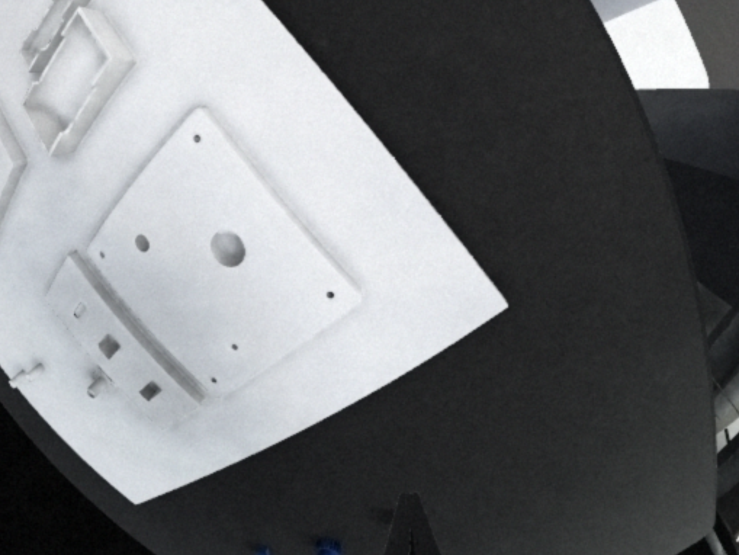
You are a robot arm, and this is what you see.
the white task board at 102,41 lateral position vs fingertips ... left: 13.5 centimeters
the spot at pixel 667,512 horizontal side vs hand ... right
gripper approach distance the white task board at 102,41 ... 4.0 centimeters
sideways move to the spot at pixel 626,135 ... right: 10.3 centimeters
the spot at pixel 523,177 target offset from the fingertips ... right: 5.2 centimeters, up: 10.5 centimeters and forward: 7.2 centimeters
fingertips to the spot at pixel 626,135 along approach axis ... 6.6 centimeters
